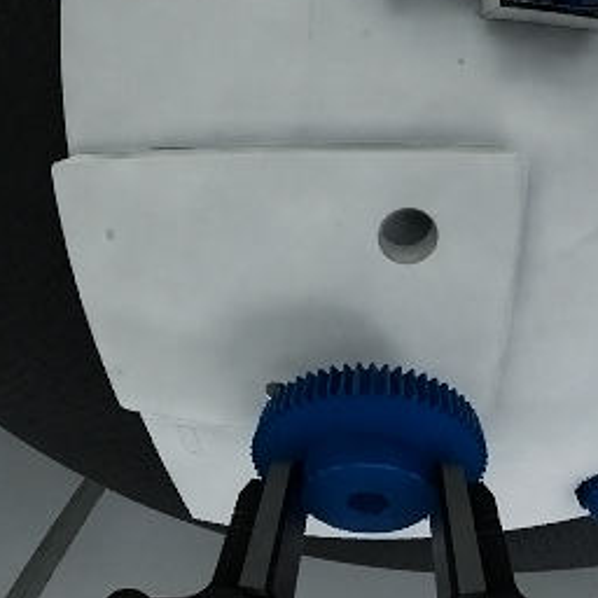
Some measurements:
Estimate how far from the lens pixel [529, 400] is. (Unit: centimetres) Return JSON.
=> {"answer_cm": 15.2}
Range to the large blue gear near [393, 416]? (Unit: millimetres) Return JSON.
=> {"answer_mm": 94}
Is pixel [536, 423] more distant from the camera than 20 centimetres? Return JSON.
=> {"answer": false}
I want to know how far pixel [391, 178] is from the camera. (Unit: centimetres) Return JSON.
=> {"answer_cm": 10.5}
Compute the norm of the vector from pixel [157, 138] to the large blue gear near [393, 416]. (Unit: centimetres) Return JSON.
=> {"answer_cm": 10.8}
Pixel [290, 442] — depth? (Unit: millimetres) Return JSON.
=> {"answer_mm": 105}
